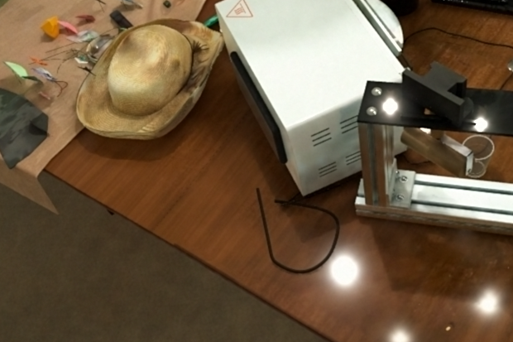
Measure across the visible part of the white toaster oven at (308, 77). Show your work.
Actual size: about 28.4 cm
Edge pixels: (249, 104), (402, 36)
Size in the image = sqrt((402 - 249)^2 + (104 - 36)^2) = 167 px
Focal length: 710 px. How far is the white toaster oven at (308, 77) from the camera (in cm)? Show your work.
Distance from the camera = focal length * actual size / size in the image = 710 * 28.4 / 167 = 120.7 cm
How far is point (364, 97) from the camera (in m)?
1.05
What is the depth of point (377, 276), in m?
1.19
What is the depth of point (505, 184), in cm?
118.0
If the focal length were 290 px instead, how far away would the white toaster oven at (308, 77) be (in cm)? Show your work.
Distance from the camera = focal length * actual size / size in the image = 290 * 28.4 / 167 = 49.3 cm
